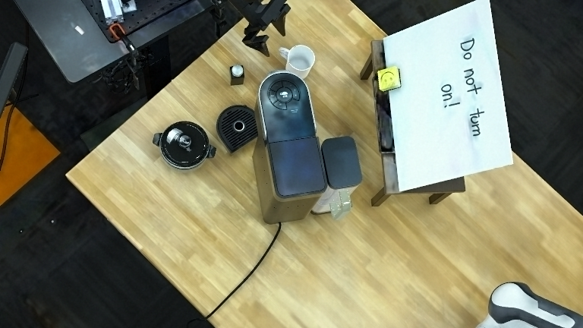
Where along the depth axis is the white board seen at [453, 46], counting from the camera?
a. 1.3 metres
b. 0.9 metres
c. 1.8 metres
c
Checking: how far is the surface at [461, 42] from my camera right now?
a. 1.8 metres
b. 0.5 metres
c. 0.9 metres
a
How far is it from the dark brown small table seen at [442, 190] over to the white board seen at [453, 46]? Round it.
0.3 metres
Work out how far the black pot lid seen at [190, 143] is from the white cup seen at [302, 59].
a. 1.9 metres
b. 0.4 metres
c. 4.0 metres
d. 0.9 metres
b
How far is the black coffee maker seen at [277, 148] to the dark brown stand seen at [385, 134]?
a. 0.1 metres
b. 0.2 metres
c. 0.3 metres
c
